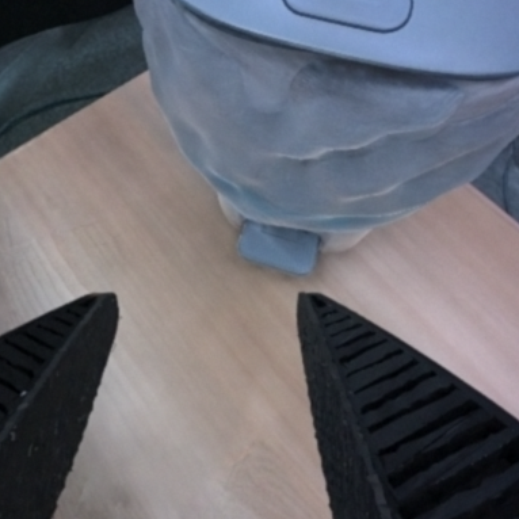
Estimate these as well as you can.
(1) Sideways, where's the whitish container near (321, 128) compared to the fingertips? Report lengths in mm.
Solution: 40 right
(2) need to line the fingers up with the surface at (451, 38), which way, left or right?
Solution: right
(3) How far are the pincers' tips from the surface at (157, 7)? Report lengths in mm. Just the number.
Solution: 133
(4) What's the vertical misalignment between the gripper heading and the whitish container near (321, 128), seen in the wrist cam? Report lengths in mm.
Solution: 22 up
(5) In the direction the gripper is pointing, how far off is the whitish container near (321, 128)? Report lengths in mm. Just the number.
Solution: 72
